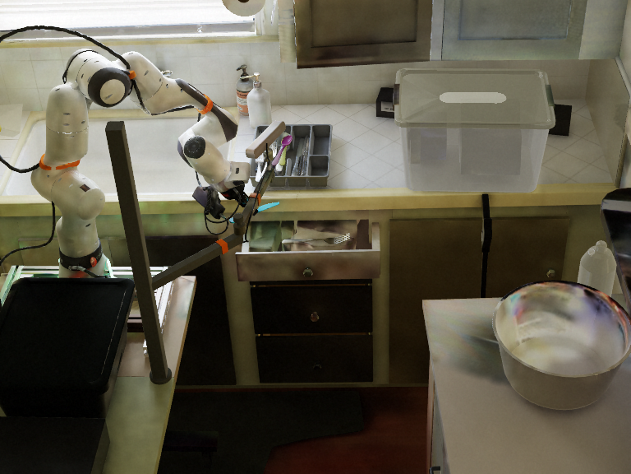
Tell me the distance between the camera and the clear plastic storage bin seen at (x=478, y=163). (in m) A rough figure will do. Answer: 3.2 m
Check whether pixel (x=543, y=11) lies at a greater depth than pixel (x=496, y=440). Reply YES or NO. Answer: YES
Looking from the camera, how much further away is pixel (x=271, y=62) than pixel (x=477, y=392)? (in m) A rough figure will do. Answer: 1.0 m
Work out how far the bowl seen at (x=550, y=355) is from the camera's viewpoint. (in m) A rough figure will do. Answer: 2.8 m
whether pixel (x=35, y=222) is farther from the viewer than pixel (x=236, y=243)
Reply YES or NO. Answer: YES
